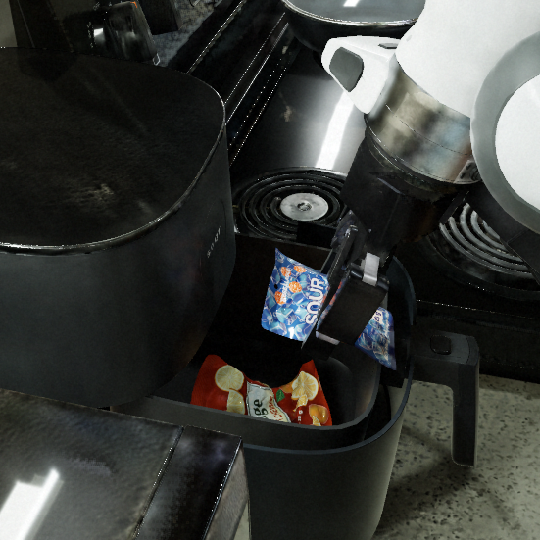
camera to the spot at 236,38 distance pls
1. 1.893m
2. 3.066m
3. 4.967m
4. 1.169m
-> 4. 1.169m
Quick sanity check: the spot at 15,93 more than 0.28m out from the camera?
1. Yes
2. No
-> 1. Yes
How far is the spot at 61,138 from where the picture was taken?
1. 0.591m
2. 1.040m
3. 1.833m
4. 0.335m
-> 1. 0.591m
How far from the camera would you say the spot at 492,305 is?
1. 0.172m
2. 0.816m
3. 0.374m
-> 2. 0.816m
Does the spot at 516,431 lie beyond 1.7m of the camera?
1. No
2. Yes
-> 1. No
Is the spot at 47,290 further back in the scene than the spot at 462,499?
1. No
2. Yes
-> 1. No
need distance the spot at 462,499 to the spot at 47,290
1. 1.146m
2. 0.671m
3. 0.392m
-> 3. 0.392m
